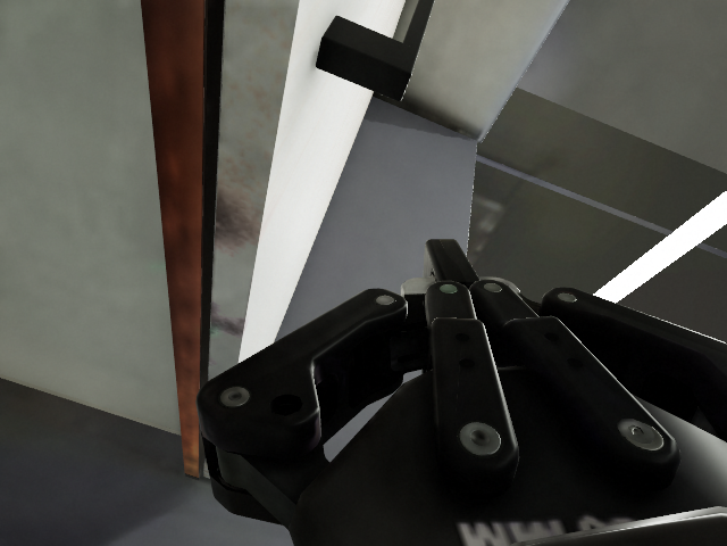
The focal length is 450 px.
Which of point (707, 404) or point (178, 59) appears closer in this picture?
point (707, 404)

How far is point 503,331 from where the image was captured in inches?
4.17

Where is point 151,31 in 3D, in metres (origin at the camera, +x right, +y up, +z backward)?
(-0.058, 0.067, -0.125)

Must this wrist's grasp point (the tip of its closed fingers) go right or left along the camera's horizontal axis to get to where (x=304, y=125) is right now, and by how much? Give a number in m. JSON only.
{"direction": "left", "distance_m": 0.052}

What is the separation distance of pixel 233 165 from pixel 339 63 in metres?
0.053

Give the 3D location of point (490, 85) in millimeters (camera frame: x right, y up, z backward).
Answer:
(303, 448, -1088)

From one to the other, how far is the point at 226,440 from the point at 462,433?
0.042 metres

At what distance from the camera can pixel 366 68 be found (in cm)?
16.2

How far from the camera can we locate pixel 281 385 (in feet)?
0.291

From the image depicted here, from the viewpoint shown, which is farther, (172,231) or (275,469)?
(172,231)

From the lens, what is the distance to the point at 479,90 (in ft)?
3.615

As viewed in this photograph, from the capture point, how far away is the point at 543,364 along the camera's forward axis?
0.090m

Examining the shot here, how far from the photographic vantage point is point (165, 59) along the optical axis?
0.131m

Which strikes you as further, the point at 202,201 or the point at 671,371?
the point at 202,201

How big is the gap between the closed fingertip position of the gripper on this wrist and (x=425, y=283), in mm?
34

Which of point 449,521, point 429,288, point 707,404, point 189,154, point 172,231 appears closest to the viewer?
point 449,521

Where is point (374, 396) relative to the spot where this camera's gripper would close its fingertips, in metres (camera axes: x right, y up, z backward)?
(-0.024, -0.036, 0.049)

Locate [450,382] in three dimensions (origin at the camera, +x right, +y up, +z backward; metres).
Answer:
(0.016, -0.020, -0.083)

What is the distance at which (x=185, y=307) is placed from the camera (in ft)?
0.788

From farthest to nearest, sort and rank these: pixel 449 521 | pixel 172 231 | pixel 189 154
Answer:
pixel 172 231 → pixel 189 154 → pixel 449 521

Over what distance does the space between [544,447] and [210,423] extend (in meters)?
0.059

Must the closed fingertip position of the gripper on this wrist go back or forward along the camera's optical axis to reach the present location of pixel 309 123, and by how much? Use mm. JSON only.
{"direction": "forward", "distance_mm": 36}

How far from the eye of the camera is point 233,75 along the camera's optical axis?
0.429ft

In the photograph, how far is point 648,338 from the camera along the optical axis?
10.5 centimetres

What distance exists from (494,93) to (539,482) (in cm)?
116.6

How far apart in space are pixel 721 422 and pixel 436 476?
0.201 ft

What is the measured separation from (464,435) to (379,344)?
50 mm
